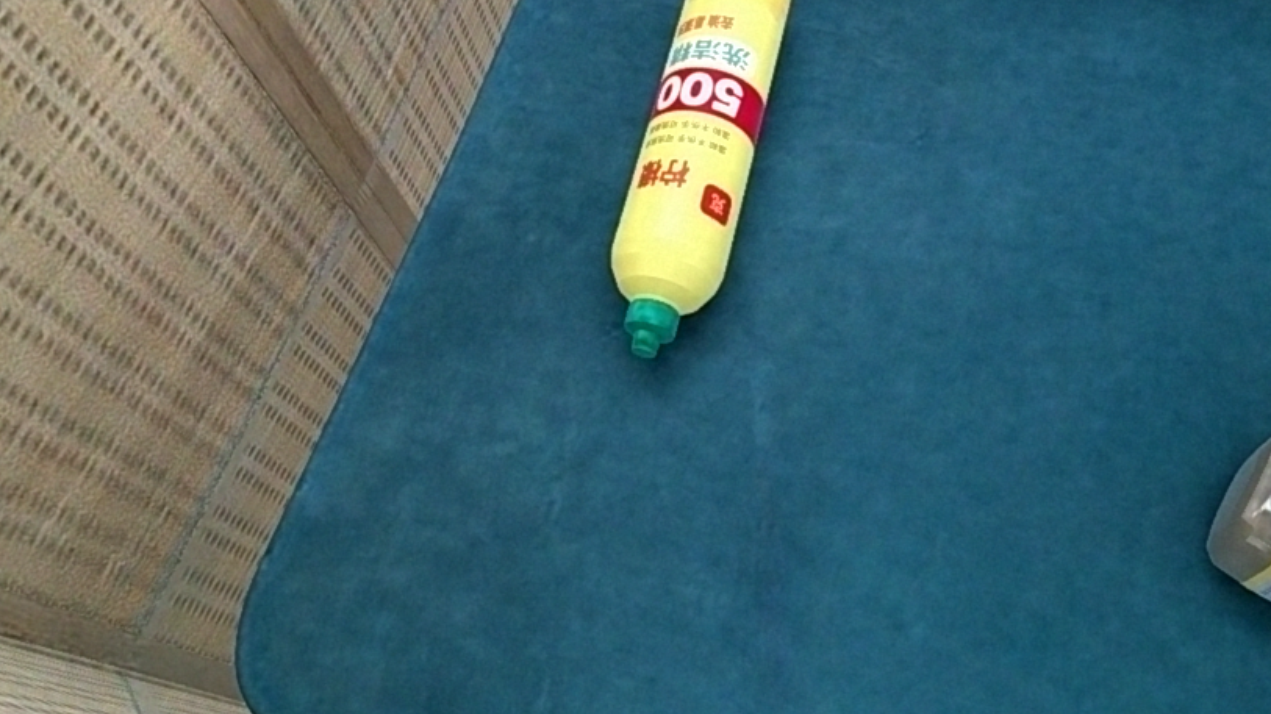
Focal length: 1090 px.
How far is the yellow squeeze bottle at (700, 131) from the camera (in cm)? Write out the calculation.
True size: about 5.8 cm
Endpoints: (650, 117), (754, 147)
Apparent size = sqrt((754 - 650)^2 + (147 - 117)^2) = 108 px
Distance = focal length * true size / apparent size = 1090 * 5.8 / 108 = 58.5 cm
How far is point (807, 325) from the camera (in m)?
0.562
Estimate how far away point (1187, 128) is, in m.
0.575
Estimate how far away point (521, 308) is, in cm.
59.9
